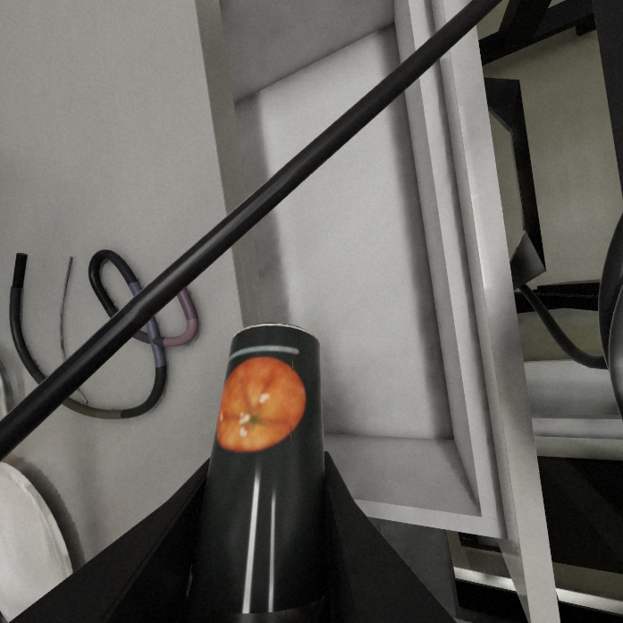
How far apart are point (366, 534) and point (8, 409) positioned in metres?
0.492

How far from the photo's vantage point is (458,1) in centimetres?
17.4

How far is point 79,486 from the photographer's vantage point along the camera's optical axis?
0.292 meters

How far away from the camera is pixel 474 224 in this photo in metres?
0.182

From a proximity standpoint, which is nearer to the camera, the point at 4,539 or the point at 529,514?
the point at 529,514

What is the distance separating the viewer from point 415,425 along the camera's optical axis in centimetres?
34.9

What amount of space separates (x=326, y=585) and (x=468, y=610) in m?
0.364

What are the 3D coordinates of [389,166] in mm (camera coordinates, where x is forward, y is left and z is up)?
(334, -102, 191)

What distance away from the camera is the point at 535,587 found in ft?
0.615

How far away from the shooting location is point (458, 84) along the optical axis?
0.178 m

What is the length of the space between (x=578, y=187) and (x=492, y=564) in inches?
42.41

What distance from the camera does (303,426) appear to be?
0.084 m

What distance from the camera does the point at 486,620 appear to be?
0.918ft

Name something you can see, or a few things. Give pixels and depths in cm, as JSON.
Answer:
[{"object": "black cylindrical container", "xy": [266, 424], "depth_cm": 8.0}]

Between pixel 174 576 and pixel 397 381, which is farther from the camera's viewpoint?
pixel 397 381

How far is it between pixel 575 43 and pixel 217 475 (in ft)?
4.662

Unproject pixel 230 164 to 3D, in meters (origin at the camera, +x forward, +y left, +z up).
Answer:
(0.213, 0.070, 0.127)

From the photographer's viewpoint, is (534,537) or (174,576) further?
(534,537)
